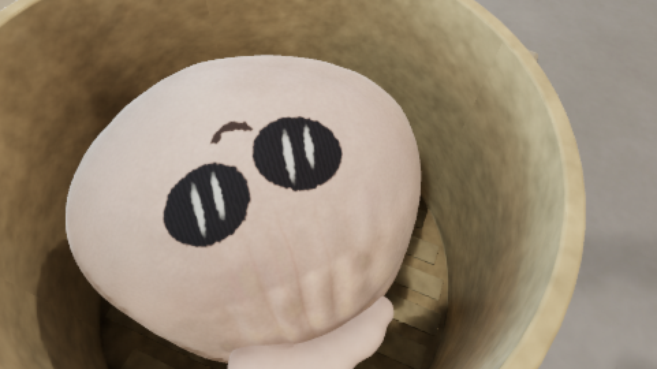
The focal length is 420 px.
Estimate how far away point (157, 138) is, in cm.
8.9
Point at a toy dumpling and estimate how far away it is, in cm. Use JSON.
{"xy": [206, 163], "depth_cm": 8.5}
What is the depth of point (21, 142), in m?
0.106
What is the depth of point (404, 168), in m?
0.105
